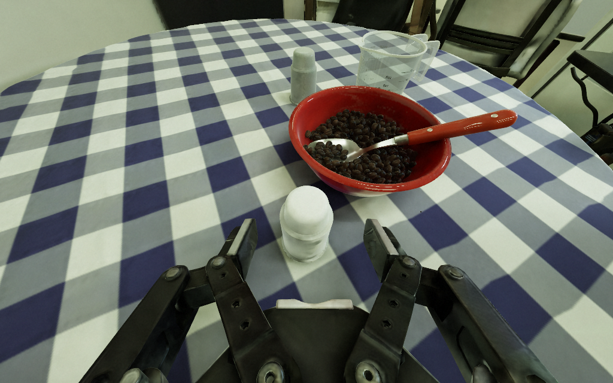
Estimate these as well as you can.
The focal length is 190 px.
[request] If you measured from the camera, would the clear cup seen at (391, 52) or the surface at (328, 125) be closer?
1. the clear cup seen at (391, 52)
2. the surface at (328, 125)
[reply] 2. the surface at (328, 125)
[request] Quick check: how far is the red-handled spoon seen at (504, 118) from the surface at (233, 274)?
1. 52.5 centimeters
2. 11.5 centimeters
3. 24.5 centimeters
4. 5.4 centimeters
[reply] 3. 24.5 centimeters
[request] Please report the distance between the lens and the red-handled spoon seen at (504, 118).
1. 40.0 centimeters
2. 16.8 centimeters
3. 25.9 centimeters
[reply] 2. 16.8 centimeters
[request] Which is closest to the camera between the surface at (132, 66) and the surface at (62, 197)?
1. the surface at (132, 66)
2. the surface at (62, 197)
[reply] 2. the surface at (62, 197)
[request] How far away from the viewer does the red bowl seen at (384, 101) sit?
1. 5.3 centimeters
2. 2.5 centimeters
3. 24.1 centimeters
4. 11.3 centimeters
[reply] 3. 24.1 centimeters
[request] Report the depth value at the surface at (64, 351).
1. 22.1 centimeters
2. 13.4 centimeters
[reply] 2. 13.4 centimeters
